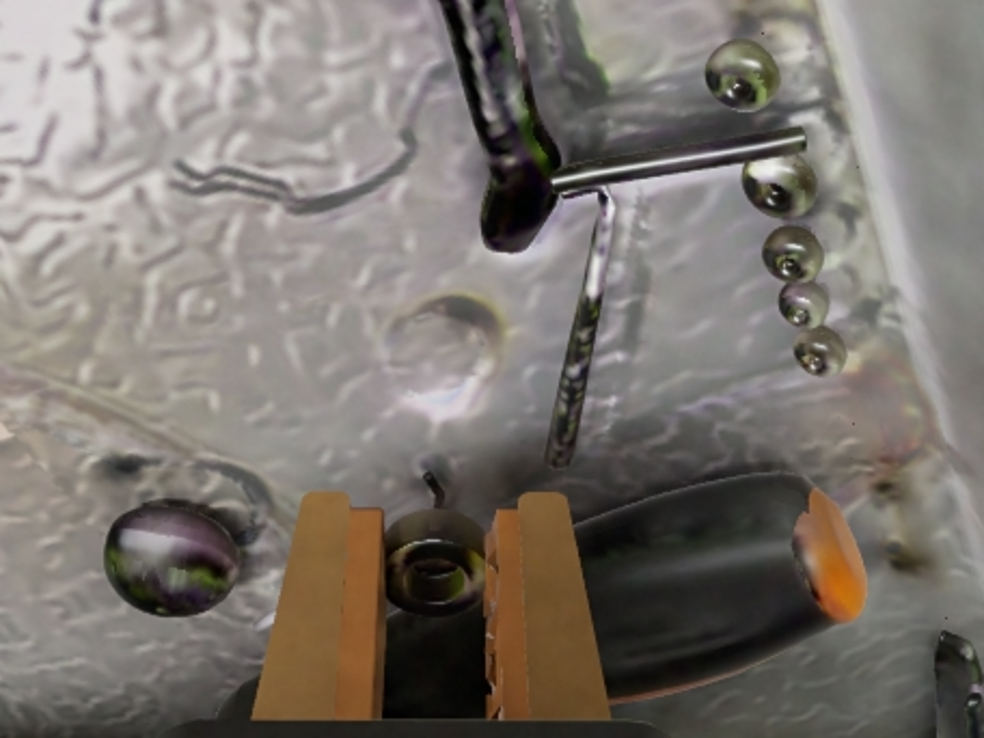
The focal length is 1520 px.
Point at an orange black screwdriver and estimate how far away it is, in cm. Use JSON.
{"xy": [667, 594], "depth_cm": 15.9}
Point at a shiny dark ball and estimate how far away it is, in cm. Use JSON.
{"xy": [162, 549], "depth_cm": 16.8}
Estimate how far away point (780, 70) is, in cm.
14.2
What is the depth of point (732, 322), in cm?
16.0
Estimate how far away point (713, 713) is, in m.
0.20
